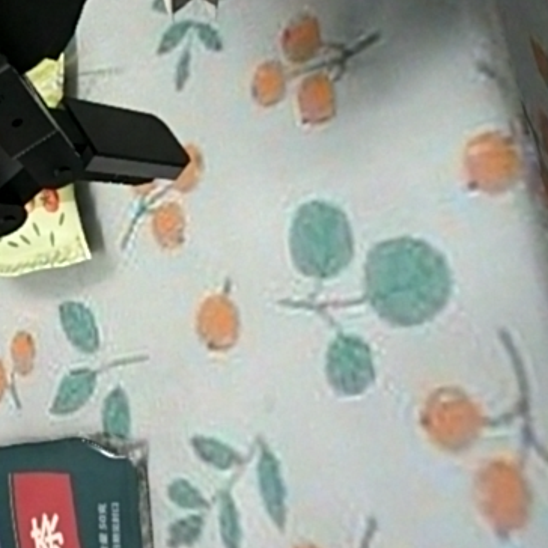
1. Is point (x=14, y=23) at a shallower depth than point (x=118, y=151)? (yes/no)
yes
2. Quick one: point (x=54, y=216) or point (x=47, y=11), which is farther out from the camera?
point (x=54, y=216)
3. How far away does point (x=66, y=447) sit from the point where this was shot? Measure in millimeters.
390
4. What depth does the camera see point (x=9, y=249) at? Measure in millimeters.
394
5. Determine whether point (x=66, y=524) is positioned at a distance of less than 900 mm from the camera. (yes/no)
yes
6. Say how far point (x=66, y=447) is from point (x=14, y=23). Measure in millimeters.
283
